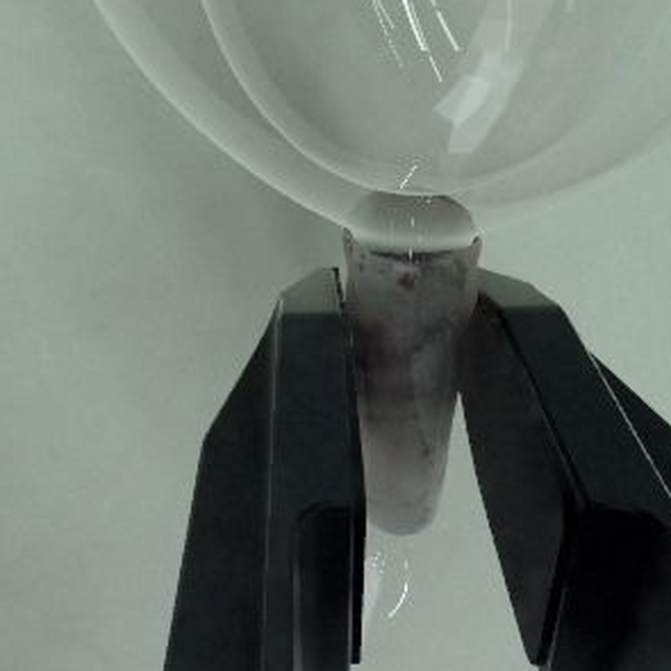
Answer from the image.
(1) Taking pixel (14, 167) as the reference, how far behind it is pixel (137, 303) in depth?
Solution: ~2.8 cm.
(2) How far from the camera would you say pixel (219, 160) is?
Solution: ~14.3 cm.
(3) Estimate how far from the lens pixel (48, 271) is.
Solution: ~13.7 cm.
(4) How much is the distance from pixel (48, 271) to pixel (14, 167)?
Solution: ~2.6 cm.
